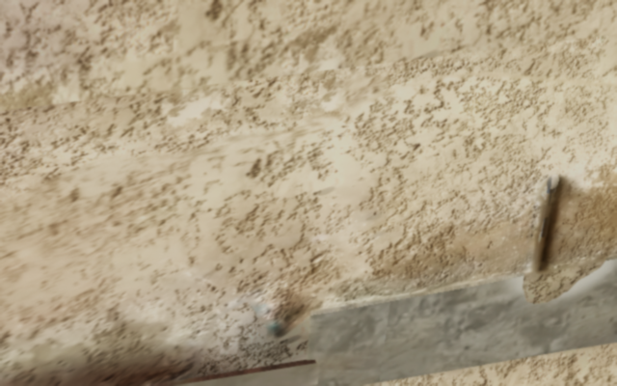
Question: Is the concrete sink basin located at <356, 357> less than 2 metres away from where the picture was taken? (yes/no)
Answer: No.

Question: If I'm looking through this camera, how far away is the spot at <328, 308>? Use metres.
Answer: 3.22 metres.

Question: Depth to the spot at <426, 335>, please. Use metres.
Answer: 3.35 metres.

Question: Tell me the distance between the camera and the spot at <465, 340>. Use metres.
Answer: 3.39 metres.

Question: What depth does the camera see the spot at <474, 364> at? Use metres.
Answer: 3.45 metres.

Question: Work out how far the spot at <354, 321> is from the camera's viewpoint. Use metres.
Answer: 3.27 metres.

